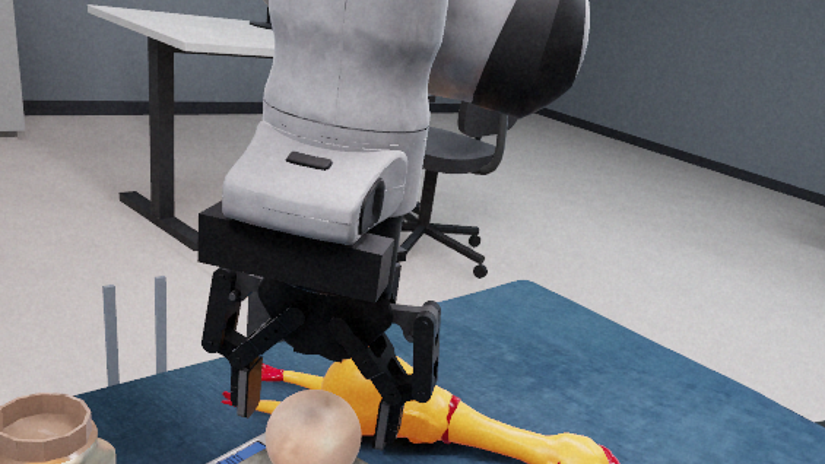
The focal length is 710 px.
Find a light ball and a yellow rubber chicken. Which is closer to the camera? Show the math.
Light ball: pixel (323, 447), depth ≈ 44.7 cm
Yellow rubber chicken: pixel (574, 461), depth ≈ 57.5 cm
Comparison: 44.7 < 57.5
Answer: light ball
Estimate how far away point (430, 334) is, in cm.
42.0
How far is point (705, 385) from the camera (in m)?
0.780
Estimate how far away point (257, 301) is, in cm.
94.3
